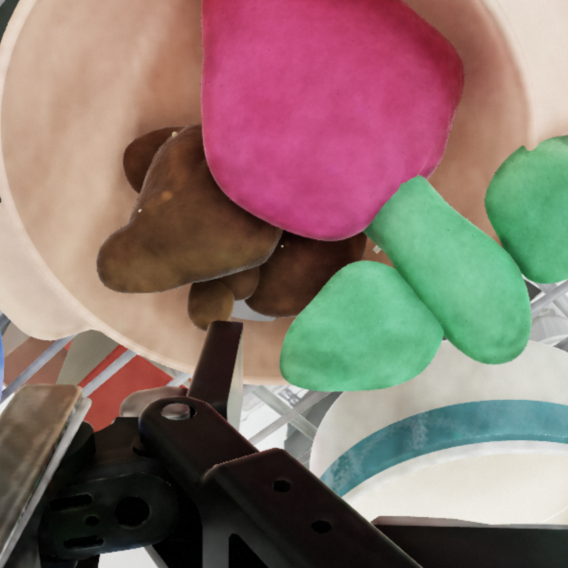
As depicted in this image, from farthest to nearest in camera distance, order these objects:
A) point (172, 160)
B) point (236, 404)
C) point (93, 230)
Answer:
1. point (93, 230)
2. point (172, 160)
3. point (236, 404)

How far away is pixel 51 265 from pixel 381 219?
0.265 feet

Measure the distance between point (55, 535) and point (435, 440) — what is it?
4.78 inches

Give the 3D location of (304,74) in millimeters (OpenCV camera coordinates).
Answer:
(4, -44, 158)

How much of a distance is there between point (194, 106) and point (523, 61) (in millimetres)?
96

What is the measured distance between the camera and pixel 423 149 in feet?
0.54

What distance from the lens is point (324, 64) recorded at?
0.520 feet

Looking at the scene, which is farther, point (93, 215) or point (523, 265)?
point (93, 215)

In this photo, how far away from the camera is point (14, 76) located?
163 millimetres

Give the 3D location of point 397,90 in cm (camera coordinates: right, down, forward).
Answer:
(2.4, -4.1, 16.2)

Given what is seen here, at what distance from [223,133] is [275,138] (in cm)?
1.2

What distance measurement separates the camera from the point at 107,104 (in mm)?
204

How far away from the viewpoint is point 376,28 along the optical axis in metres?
0.16

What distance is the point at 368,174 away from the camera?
161 mm

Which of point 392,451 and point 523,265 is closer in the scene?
point 523,265

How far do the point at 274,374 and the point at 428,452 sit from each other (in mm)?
49

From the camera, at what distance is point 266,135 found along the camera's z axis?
6.27 inches

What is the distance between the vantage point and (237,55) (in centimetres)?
16.2

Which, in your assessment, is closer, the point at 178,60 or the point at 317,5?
the point at 317,5

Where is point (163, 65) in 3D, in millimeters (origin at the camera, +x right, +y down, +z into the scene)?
(-33, -59, 206)

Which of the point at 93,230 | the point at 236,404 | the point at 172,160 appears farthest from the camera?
the point at 93,230

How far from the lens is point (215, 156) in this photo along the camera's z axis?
16.5cm
